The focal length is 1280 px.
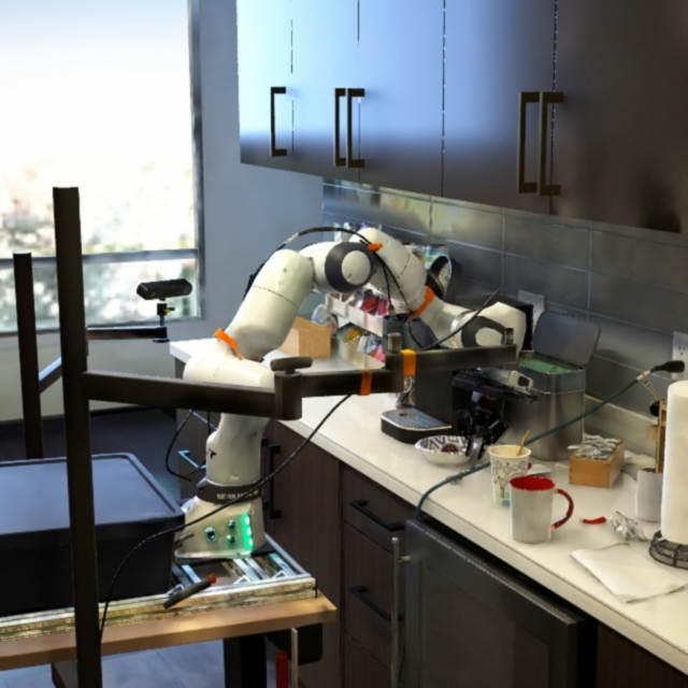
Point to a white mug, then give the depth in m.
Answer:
(541,493), 2.448 m

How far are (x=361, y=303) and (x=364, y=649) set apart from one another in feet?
3.966

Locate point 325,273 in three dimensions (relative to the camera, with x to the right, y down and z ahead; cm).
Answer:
(-3.8, -14.3, 259.6)

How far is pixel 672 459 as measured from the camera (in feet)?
7.680

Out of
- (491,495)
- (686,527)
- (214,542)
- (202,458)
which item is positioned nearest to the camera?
(686,527)

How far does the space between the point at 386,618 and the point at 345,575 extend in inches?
12.20

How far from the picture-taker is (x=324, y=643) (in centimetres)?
339.9

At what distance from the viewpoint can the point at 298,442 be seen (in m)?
3.432

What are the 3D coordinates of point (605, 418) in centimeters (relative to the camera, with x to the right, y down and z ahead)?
(64.8, 18.5, 316.0)

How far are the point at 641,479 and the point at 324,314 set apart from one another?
70.48 inches

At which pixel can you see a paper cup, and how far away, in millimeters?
(505, 470), 2661 millimeters

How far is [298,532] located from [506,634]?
3.759 feet

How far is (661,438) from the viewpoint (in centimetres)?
277.2

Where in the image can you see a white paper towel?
[625,567]

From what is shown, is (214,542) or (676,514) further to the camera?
(214,542)

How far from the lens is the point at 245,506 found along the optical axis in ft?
8.426

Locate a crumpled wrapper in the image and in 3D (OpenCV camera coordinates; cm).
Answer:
[616,524], at (53.9, 35.6, 252.7)

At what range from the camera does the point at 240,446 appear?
8.336 ft

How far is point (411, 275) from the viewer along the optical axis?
8.908ft

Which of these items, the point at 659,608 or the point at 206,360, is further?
the point at 206,360

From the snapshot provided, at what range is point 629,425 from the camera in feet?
10.093
